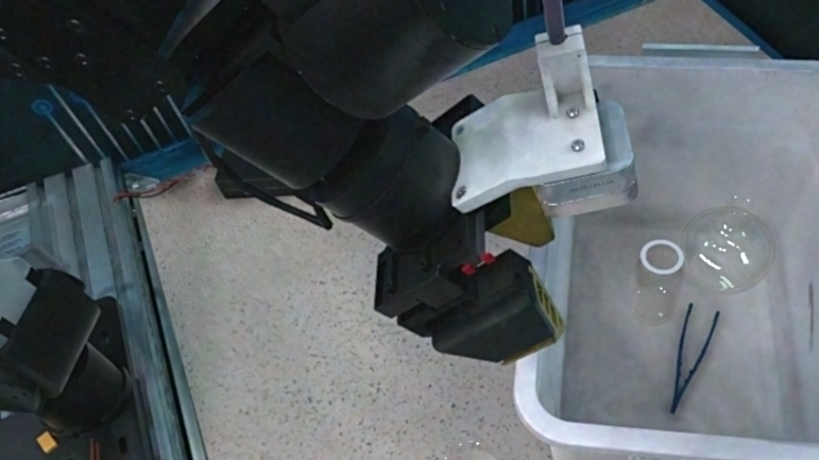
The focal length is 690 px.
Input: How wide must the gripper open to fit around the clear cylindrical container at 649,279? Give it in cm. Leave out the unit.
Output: 4.1
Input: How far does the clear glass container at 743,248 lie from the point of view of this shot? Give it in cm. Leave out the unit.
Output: 58.1
